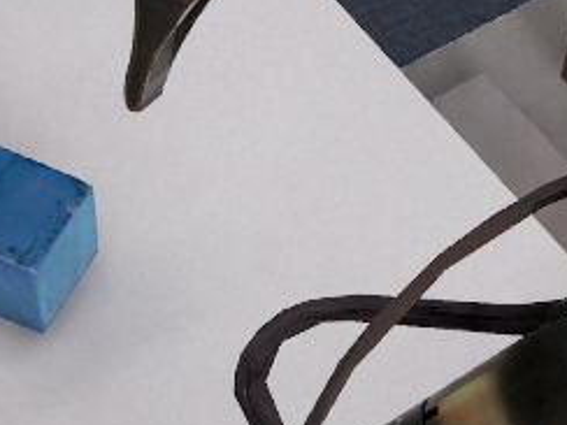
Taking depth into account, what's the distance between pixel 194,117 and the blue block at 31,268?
5.7 in

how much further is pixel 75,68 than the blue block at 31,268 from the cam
5.0 in

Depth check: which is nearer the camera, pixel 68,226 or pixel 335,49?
pixel 68,226

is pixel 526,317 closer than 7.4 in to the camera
no

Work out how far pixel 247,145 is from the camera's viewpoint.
31.0 in

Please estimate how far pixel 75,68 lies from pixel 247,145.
3.7 in

